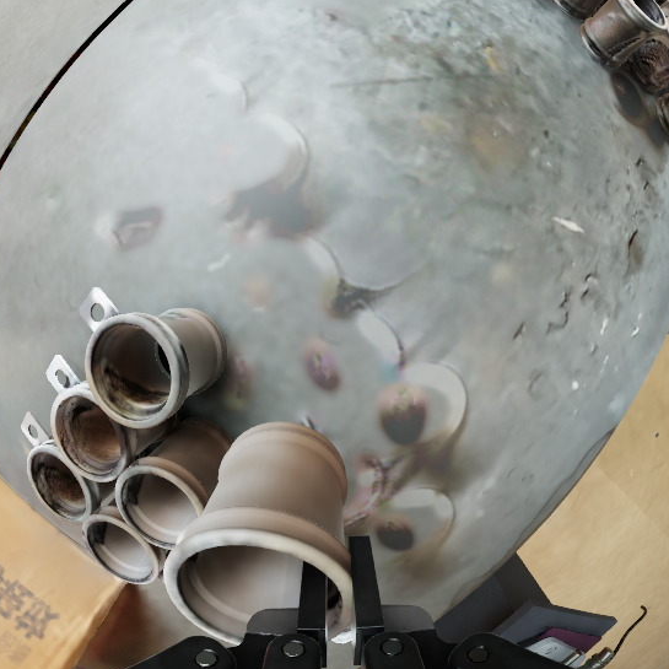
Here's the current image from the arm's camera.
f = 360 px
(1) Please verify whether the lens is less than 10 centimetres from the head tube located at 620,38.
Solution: No.
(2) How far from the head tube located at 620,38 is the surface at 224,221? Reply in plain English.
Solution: As the crow flies, the surface at 224,221 to the head tube located at 620,38 is 38.5 centimetres.
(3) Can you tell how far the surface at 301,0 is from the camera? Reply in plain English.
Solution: The depth of the surface at 301,0 is 19.9 centimetres.
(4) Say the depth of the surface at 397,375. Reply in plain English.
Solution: The surface at 397,375 is at a depth of 23.4 centimetres.
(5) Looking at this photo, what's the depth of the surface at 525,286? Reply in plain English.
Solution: From where the picture was taken, the surface at 525,286 is about 22.8 centimetres away.
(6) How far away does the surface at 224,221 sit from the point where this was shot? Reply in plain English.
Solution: The scene depth at the surface at 224,221 is 22.1 centimetres.
